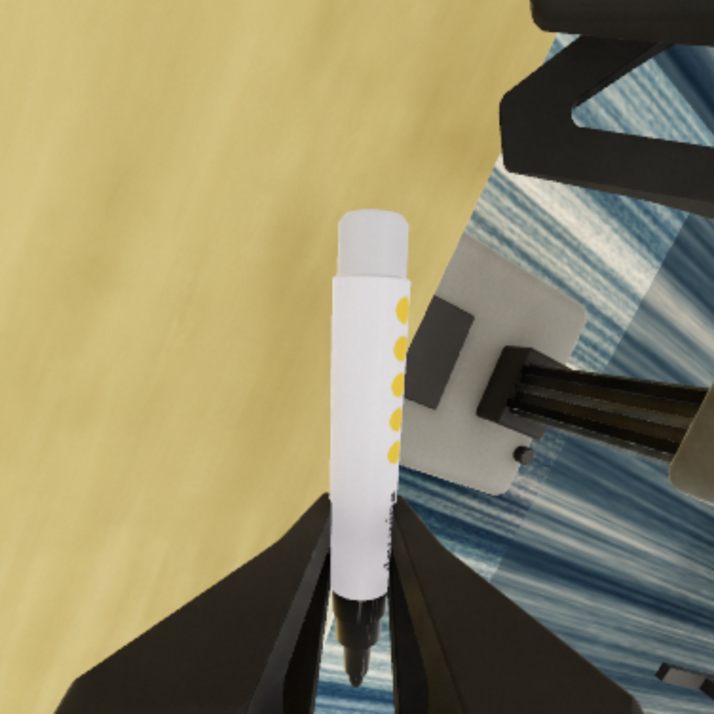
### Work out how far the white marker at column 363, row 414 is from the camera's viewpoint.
about 9.3 centimeters

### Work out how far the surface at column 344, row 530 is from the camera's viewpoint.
about 9.5 centimeters

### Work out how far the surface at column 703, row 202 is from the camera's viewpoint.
about 10.6 centimeters

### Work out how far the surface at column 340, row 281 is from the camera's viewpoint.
about 9.5 centimeters

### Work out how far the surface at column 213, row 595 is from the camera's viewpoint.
about 5.4 centimeters

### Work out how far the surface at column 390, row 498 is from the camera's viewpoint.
about 9.6 centimeters

